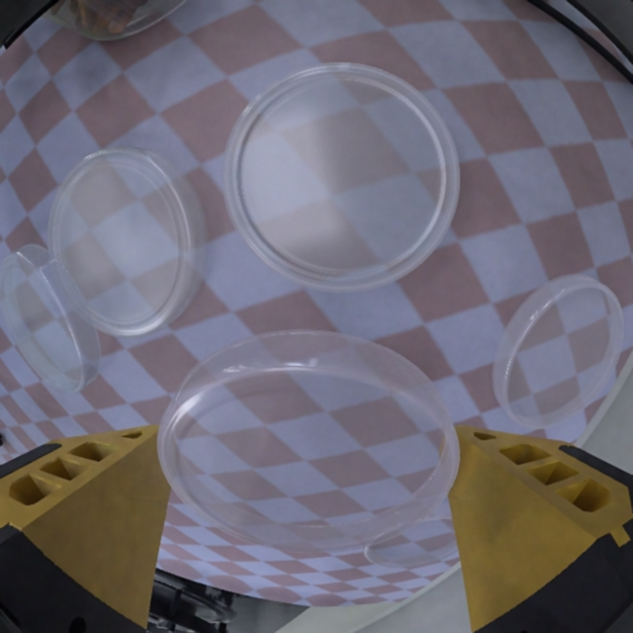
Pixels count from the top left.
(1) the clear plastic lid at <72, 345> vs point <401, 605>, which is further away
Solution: point <401, 605>
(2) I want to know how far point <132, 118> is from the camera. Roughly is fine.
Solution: 10cm
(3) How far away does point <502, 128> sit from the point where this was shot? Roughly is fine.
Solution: 10cm
